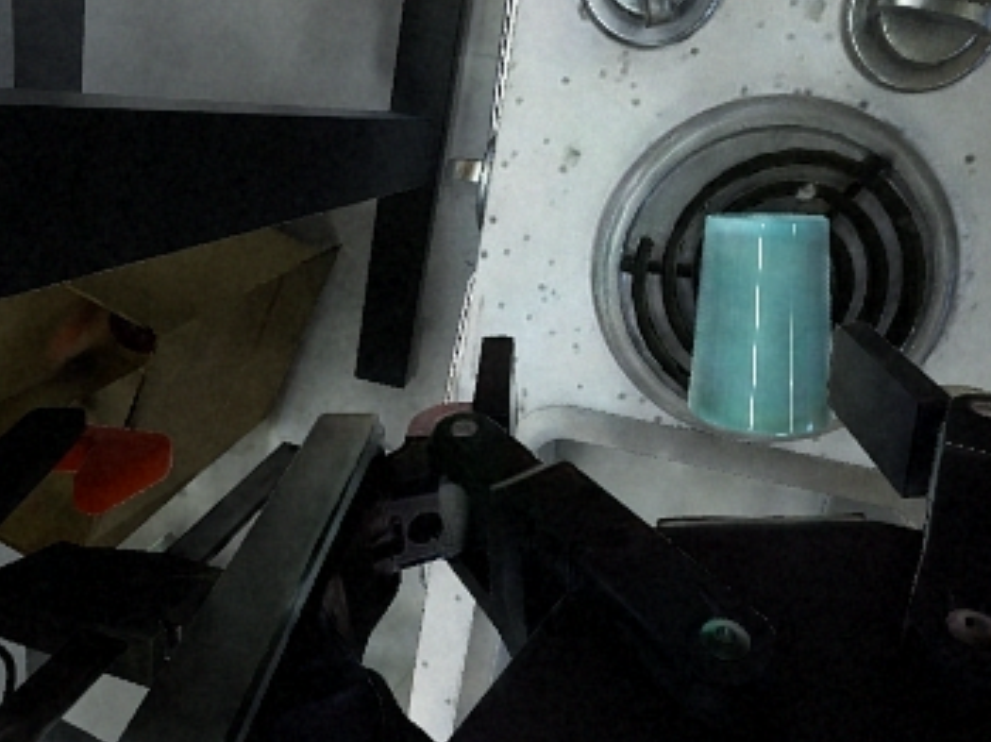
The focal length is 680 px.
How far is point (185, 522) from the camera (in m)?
1.011
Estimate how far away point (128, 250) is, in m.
0.340
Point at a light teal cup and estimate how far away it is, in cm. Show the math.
Location: (763, 380)
Edge pixels: (761, 213), (761, 433)
Apparent span = 433 - 213 = 220 px
Real span: about 6.8 cm
Distance from the camera = focal length * real span / apparent span = 680 * 6.8 / 220 = 21.0 cm
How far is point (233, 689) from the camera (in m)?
0.065
